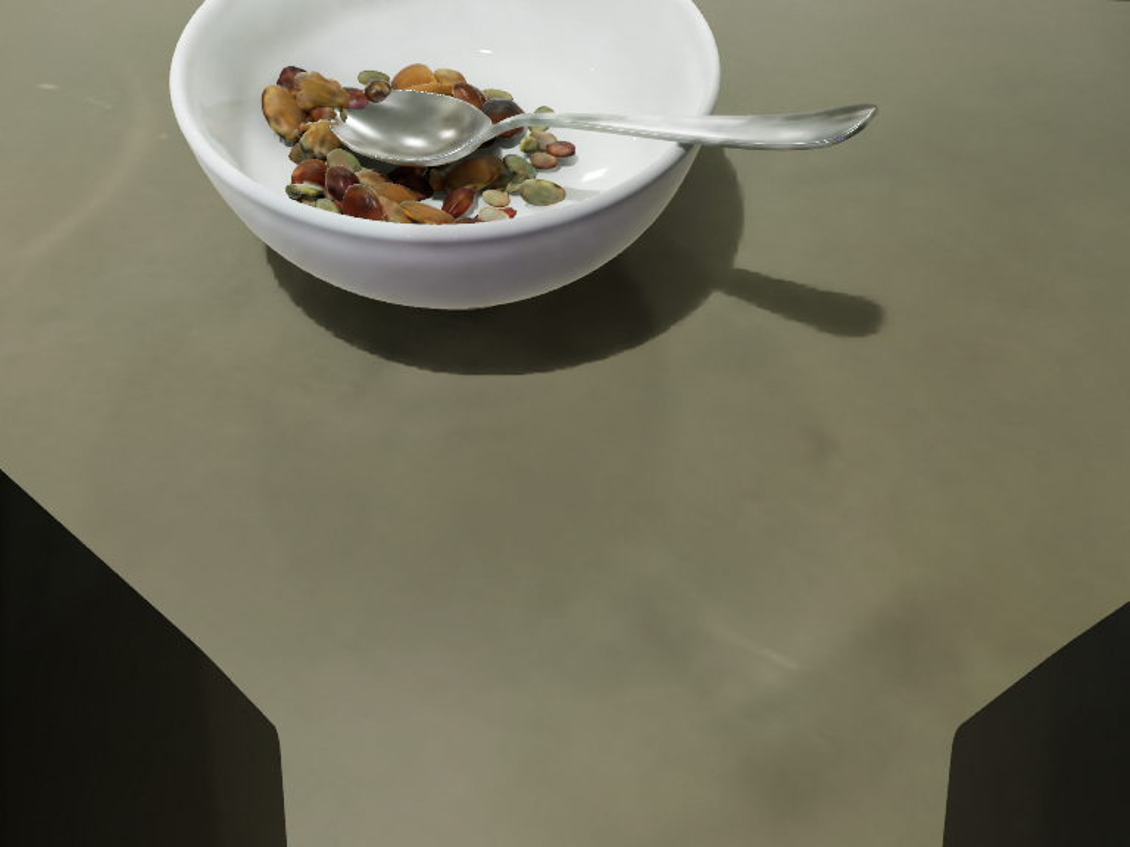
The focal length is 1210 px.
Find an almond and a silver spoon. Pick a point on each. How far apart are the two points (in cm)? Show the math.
Almond: at (486, 171), depth ≈ 39.5 cm
Silver spoon: at (402, 118), depth ≈ 40.8 cm
Difference in the image plane ≈ 3.6 cm
Depth difference = 40.8 - 39.5 = 1.3 cm
Straight-line distance = √(difference in the image plane² + depth difference²) = √(3.6² + 1.3²) = 3.8 cm
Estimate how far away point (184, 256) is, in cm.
40.6
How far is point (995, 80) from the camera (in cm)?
48.0
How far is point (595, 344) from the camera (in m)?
0.38
